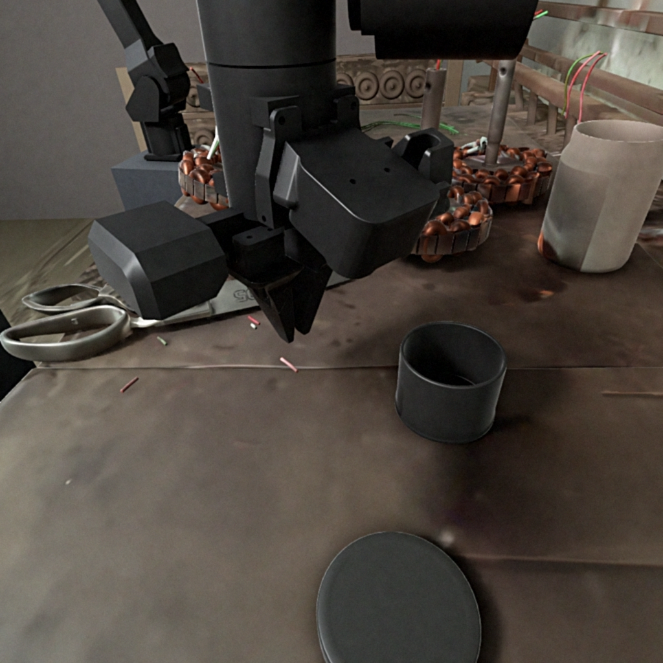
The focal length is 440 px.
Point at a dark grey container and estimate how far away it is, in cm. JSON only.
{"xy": [463, 404], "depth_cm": 22.9}
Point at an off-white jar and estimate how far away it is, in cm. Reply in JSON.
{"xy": [601, 177], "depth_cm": 33.9}
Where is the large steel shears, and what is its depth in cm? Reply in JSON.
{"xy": [70, 351], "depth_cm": 31.9}
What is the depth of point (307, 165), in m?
0.173
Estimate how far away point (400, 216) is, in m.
0.167
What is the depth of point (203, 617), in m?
0.183
